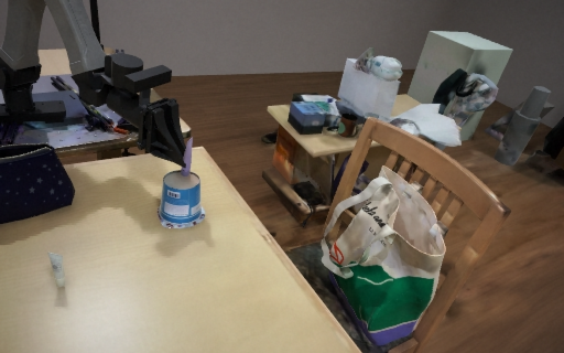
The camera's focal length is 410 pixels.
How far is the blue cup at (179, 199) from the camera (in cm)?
77.9
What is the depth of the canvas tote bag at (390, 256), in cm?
99.6
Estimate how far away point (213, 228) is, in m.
0.832
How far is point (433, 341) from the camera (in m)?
1.626
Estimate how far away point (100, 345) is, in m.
0.587
